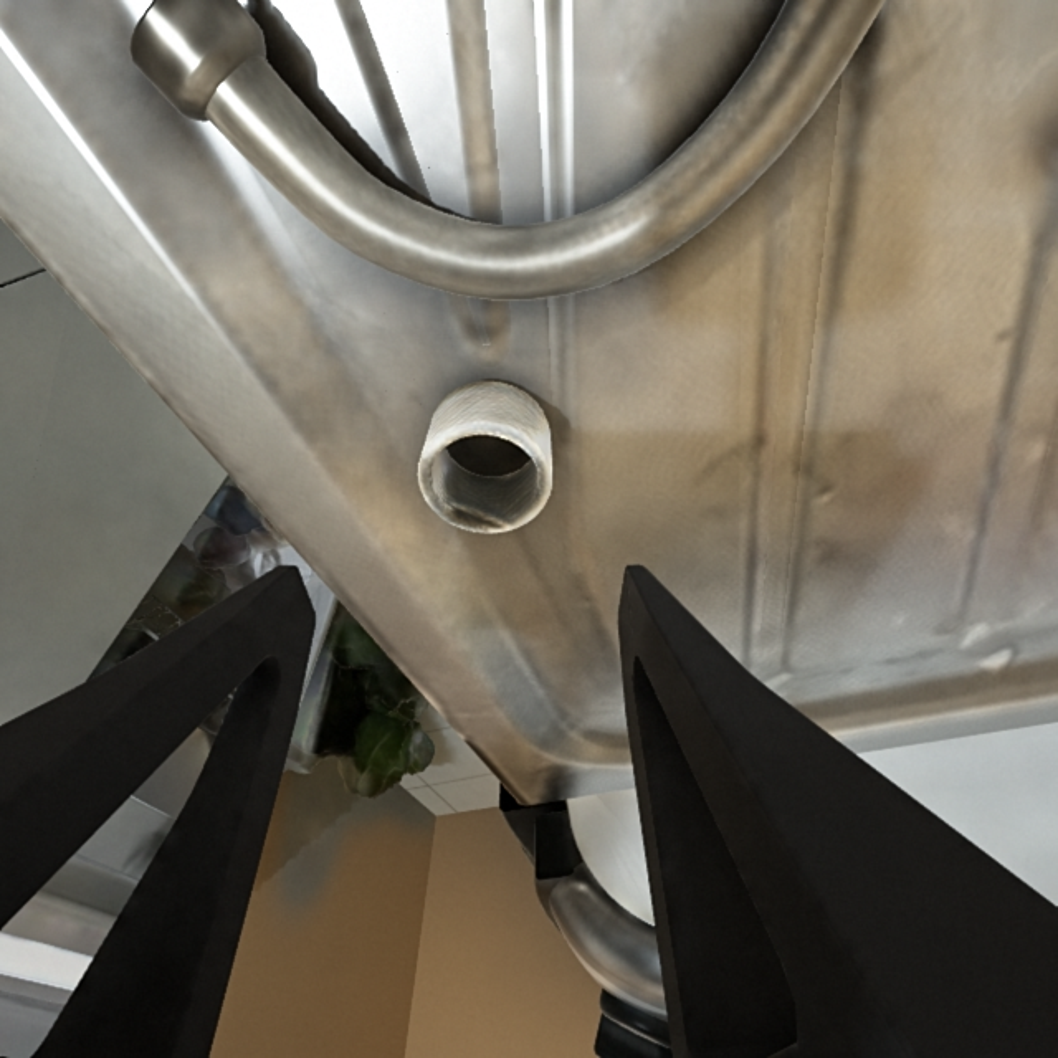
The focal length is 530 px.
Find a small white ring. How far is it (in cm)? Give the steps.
Pixel: (506, 508)
Endpoints: (485, 382), (485, 531)
Apparent size = 531 − 382 = 149 px
Actual size ≈ 3.4 cm
Depth = focal length × actual size / apparent size = 530 × 3.4 / 149 = 12.1 cm
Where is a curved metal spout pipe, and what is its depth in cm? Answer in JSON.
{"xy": [713, 167], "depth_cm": 8.5}
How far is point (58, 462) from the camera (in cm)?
70.3
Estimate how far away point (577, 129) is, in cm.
9.3
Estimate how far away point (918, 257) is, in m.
0.106
